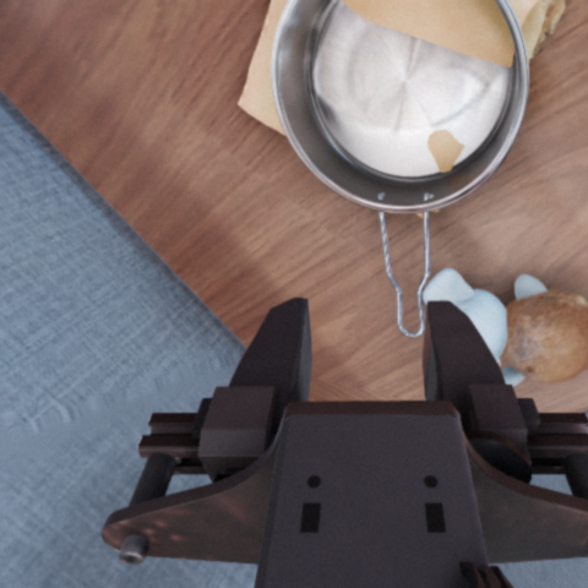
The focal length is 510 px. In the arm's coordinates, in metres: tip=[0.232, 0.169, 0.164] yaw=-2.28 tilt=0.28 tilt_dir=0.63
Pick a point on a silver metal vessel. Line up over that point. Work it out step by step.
Silver metal vessel: at (352, 72)
Where the gripper would land: (428, 199)
Gap right in the image ≈ -0.036 m
Gap up in the image ≈ 0.054 m
Image right, in the arm's axes = (cos(yaw), sin(yaw)) = (cos(-2.28), sin(-2.28)) = (-0.651, -0.759)
Image up, in the arm's axes = (-sin(yaw), cos(yaw)) = (0.759, -0.651)
Move = gap right × image right + gap up × image up = -0.036 × (-0.651, -0.759) + 0.054 × (0.759, -0.651) = (0.064, -0.008) m
New position = tip + move = (0.232, 0.169) + (0.064, -0.008) = (0.296, 0.161) m
Distance to move = √(0.064² + (-0.008)²) = 0.064 m
Already lined up (within 0.02 m)? 0.064 ≥ 0.02, so no
